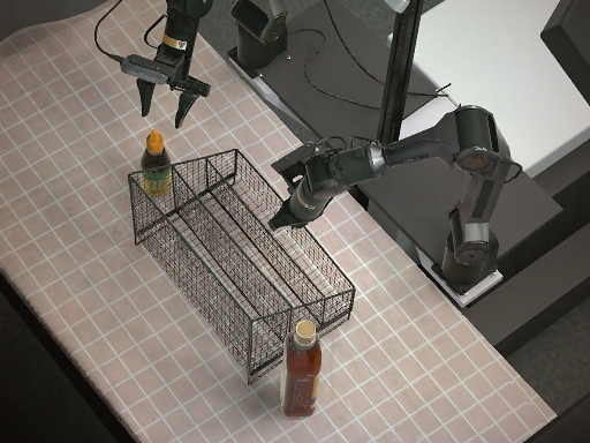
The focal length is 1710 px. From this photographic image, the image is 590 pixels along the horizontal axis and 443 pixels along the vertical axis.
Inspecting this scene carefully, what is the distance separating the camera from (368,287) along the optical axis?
3.087m

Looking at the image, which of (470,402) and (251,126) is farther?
(251,126)

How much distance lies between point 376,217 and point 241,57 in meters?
0.465

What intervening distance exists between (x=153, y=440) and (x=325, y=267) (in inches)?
18.01

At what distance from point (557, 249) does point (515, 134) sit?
21.56 inches

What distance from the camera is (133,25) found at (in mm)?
3369

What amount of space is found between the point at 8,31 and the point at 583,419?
206.4 cm

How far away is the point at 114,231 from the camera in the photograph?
312.0cm

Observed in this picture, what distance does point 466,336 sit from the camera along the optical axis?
304.4 cm

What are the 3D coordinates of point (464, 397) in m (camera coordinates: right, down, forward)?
(0.297, 0.307, 2.981)

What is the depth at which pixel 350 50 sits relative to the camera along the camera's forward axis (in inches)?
131.32

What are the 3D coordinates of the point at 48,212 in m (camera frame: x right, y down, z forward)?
(-0.452, -0.016, 3.136)

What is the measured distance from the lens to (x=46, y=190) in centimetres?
316.0

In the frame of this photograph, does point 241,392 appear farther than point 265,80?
No

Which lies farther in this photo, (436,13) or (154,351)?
(436,13)

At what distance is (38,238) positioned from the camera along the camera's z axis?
3.107 m

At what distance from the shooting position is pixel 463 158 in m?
2.708
